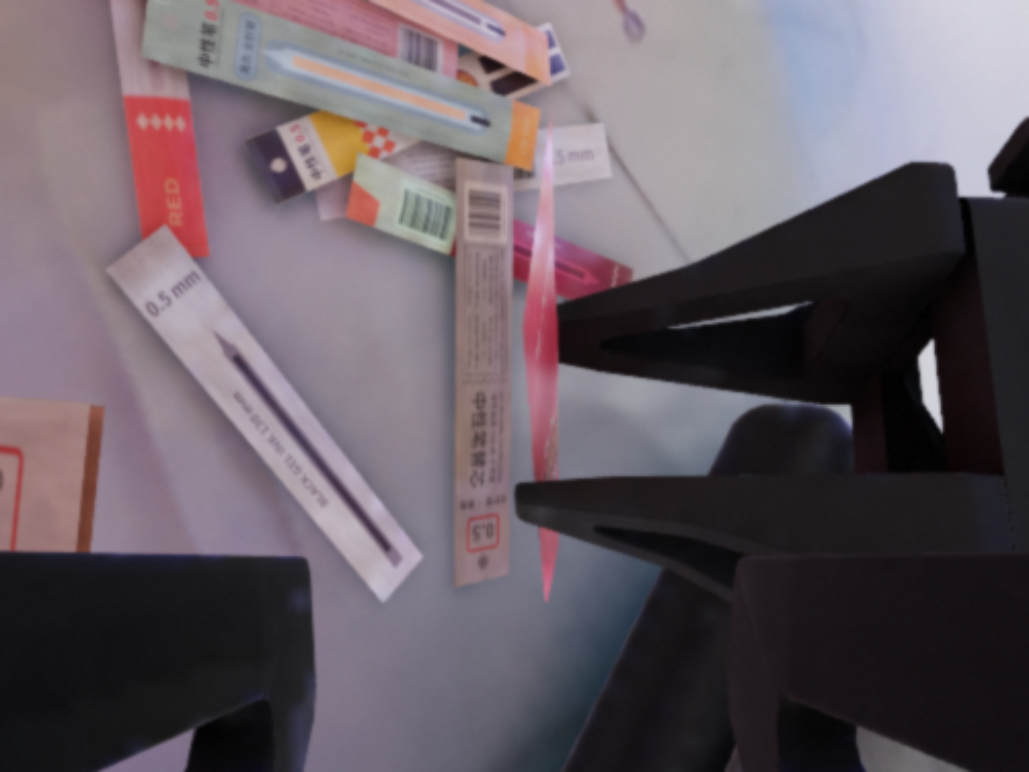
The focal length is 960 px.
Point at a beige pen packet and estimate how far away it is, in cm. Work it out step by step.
Position in the image: (479, 196)
Opposite edges: (481, 580), (485, 162)
Span in the image = sqrt((485 - 481)^2 + (580 - 162)^2) = 418 px
Real span: about 18.9 cm
Distance = focal length * real span / span in the image = 960 * 18.9 / 418 = 43.4 cm
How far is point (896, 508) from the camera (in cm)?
14.6
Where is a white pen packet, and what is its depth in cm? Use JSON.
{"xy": [187, 317], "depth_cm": 34.6}
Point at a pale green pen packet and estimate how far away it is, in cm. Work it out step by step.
Position in the image: (479, 122)
Opposite edges: (146, 14), (533, 149)
Span in the image = sqrt((533 - 146)^2 + (149 - 14)^2) = 410 px
Real span: about 17.3 cm
Distance = focal length * real span / span in the image = 960 * 17.3 / 410 = 40.5 cm
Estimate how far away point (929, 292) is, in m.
0.170
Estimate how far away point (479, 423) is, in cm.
43.1
